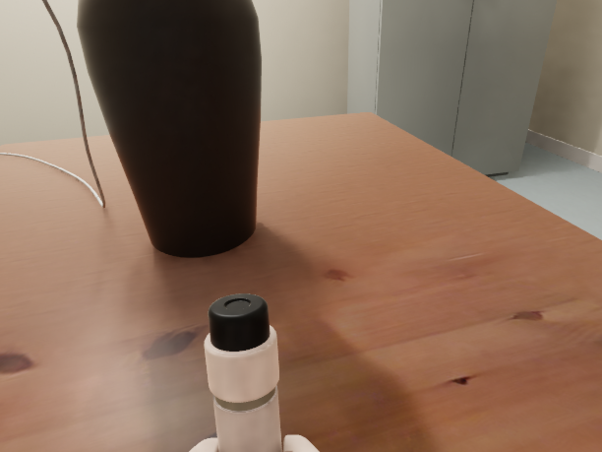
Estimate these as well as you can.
closer one (the white marker seen at (x=235, y=386), the surface at (x=447, y=310)) - the white marker seen at (x=235, y=386)
closer one (the surface at (x=449, y=249), the surface at (x=408, y=294)) - the surface at (x=408, y=294)
the surface at (x=196, y=366) range from camera - 309 millimeters
the surface at (x=503, y=337) depth value - 326 millimeters
depth of the surface at (x=72, y=335) - 342 millimeters
viewer distance to the surface at (x=205, y=88) - 342 millimeters
